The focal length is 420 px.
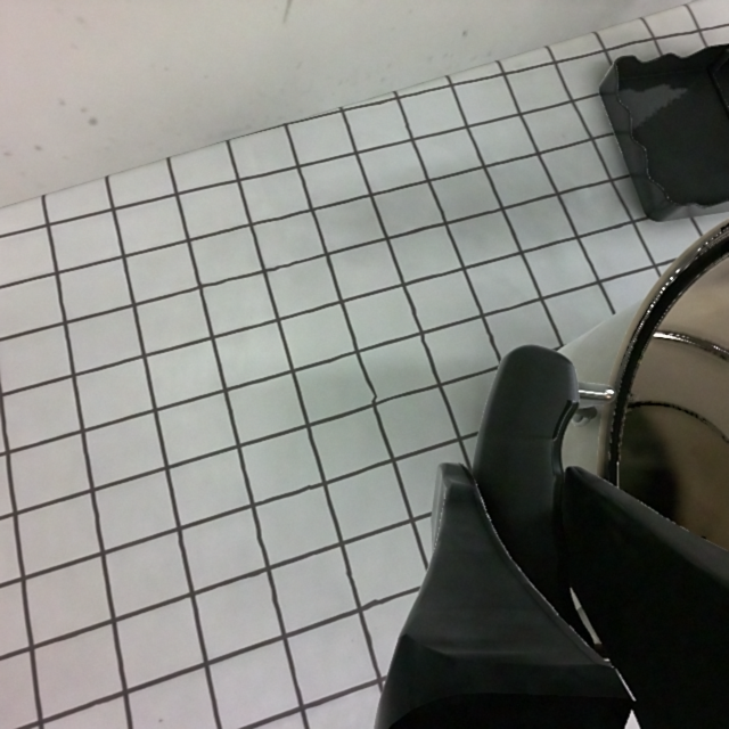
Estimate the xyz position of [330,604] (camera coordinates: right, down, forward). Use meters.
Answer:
(-0.021, 0.147, 0.260)

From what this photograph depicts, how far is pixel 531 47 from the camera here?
365mm

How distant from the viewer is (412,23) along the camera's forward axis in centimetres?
30.2

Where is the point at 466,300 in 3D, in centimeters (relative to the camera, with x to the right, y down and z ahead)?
(7.5, -4.7, 31.1)

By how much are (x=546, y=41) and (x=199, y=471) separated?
0.447 metres

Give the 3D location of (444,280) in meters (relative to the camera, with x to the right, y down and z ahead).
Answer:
(0.060, -0.062, 0.314)

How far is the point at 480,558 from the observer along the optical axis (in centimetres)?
6.8

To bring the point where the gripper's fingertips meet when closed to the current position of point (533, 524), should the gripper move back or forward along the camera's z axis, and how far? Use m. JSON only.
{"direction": "back", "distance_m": 0.022}

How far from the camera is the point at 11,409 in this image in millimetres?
281

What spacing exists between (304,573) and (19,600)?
6.72 inches

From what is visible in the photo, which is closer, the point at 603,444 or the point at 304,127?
the point at 603,444

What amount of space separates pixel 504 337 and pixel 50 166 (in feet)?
1.136

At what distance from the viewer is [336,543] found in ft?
0.882

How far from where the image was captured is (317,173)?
33.1cm

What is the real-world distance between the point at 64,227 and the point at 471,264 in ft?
0.993

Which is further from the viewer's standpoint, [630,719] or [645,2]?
[645,2]

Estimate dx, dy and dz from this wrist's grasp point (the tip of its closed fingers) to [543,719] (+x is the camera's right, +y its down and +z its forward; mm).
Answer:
(-21, -1, -74)

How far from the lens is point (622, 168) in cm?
34.3

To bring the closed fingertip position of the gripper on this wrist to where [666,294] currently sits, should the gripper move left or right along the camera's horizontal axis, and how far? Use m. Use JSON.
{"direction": "right", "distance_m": 0.063}

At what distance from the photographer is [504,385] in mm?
102

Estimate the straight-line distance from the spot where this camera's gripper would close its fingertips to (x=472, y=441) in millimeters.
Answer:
177

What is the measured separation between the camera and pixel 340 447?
283mm

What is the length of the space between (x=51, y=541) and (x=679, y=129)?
55.4 centimetres

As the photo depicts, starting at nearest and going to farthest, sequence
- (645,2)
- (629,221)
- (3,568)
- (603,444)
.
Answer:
(603,444)
(3,568)
(629,221)
(645,2)

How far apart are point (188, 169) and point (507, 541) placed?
343mm

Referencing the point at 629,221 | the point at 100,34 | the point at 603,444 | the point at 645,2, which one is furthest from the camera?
the point at 645,2

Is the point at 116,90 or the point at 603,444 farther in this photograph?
the point at 116,90
